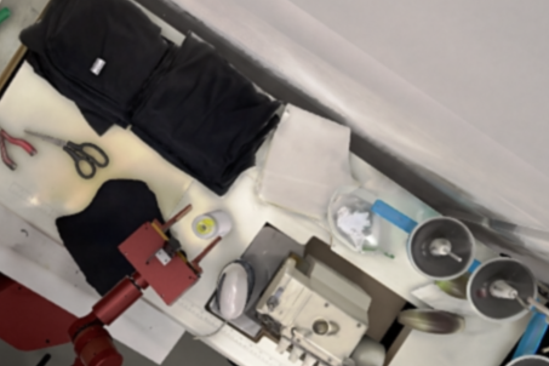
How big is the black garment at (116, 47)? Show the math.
Physical size: about 20.7 cm
Endpoints: (61, 14), (152, 70)
Apparent size = sqrt((152 - 61)^2 + (70 - 14)^2) = 107 px
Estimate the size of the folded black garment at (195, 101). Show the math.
Physical size: about 21.9 cm
Endpoints: (161, 76), (250, 142)
Apparent size = sqrt((250 - 161)^2 + (142 - 76)^2) = 111 px
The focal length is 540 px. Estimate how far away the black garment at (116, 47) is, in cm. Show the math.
Distance from the camera = focal length * physical size / apparent size = 540 * 20.7 / 107 = 104.5 cm
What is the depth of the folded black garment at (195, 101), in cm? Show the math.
Distance from the camera = focal length * physical size / apparent size = 540 * 21.9 / 111 = 106.5 cm
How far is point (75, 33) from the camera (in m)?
1.068
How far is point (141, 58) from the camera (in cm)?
107.6
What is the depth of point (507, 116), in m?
0.580
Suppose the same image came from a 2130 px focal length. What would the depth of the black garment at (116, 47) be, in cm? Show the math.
Distance from the camera = focal length * physical size / apparent size = 2130 * 20.7 / 107 = 412.1 cm
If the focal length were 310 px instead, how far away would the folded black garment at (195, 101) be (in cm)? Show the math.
Distance from the camera = focal length * physical size / apparent size = 310 * 21.9 / 111 = 61.2 cm
